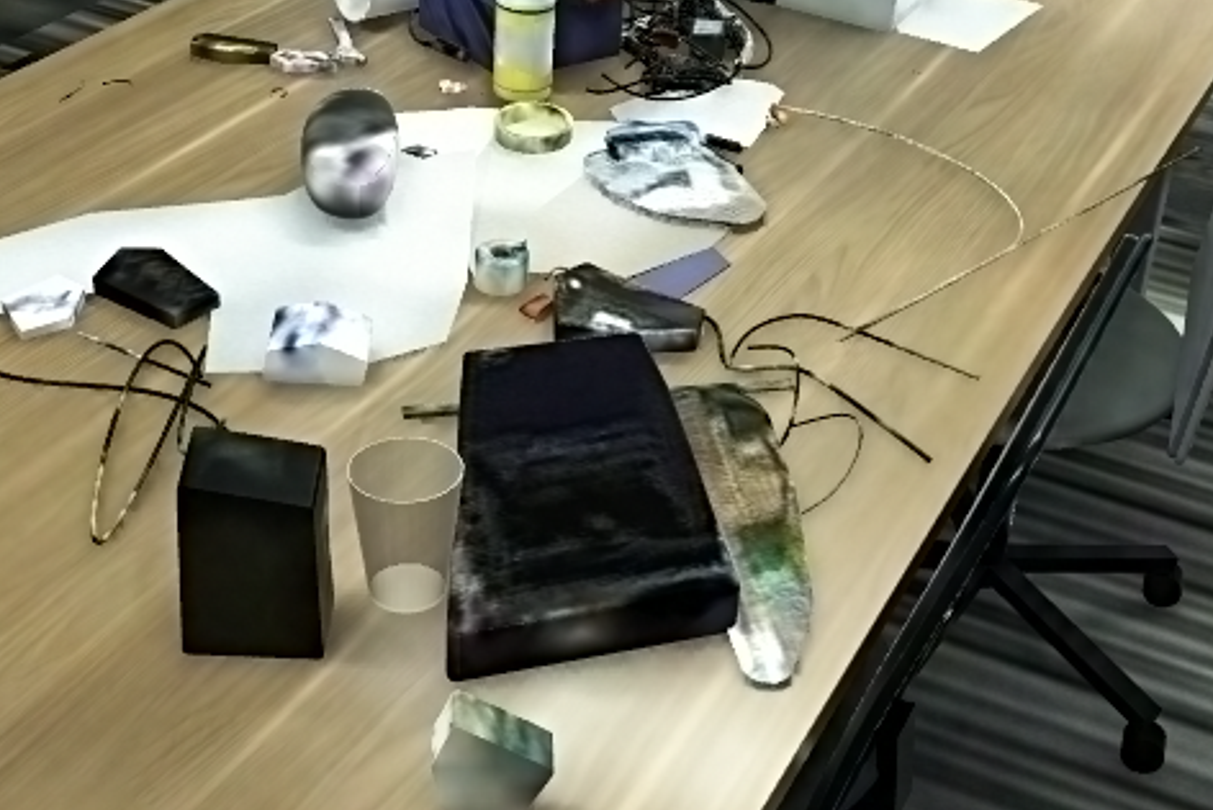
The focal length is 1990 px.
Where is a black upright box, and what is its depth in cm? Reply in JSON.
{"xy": [271, 495], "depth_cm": 137.9}
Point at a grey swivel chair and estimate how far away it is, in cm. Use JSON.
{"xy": [1144, 374], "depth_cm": 235.9}
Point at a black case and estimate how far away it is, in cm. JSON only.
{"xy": [548, 497], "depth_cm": 156.8}
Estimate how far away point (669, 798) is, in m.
1.36
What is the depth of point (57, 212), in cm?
199.7
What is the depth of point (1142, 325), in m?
2.46
